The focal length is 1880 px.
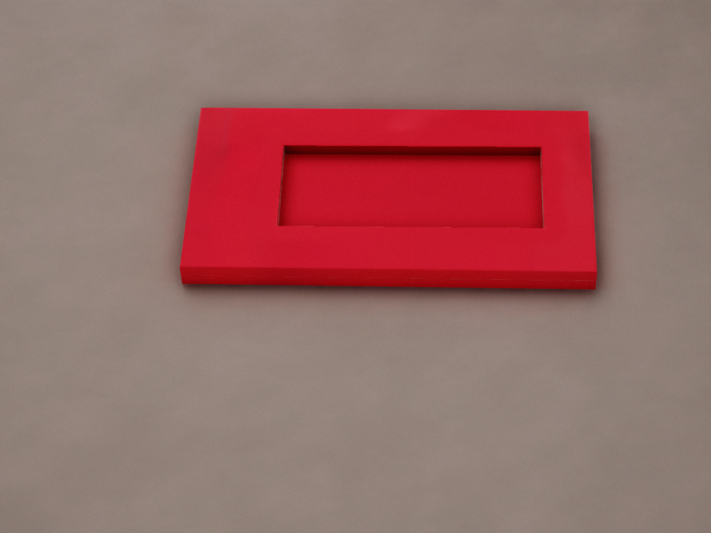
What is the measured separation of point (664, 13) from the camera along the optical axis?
1.047 m

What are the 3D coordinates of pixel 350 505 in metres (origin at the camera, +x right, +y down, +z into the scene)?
(-0.002, 0.107, 0.844)

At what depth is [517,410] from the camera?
87.5cm

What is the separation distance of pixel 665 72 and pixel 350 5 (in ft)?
0.592

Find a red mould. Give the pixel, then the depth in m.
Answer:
(516, 215), 0.944 m

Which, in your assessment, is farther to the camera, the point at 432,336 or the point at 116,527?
the point at 432,336

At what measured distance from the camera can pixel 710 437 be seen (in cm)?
86.2

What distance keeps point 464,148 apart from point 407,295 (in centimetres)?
9.3

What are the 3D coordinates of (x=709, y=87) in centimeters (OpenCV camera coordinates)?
(18.9, -9.6, 100.8)

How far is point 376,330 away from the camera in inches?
35.73

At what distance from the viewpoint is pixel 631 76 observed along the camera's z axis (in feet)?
3.330

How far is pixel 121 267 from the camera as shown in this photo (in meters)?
0.938

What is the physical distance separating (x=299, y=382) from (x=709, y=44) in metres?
0.315

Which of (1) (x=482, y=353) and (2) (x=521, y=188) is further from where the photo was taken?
(2) (x=521, y=188)

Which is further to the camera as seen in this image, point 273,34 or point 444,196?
point 273,34

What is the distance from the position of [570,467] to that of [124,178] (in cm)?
28.5

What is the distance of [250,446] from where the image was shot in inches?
34.10

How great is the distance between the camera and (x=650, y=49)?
1028 millimetres
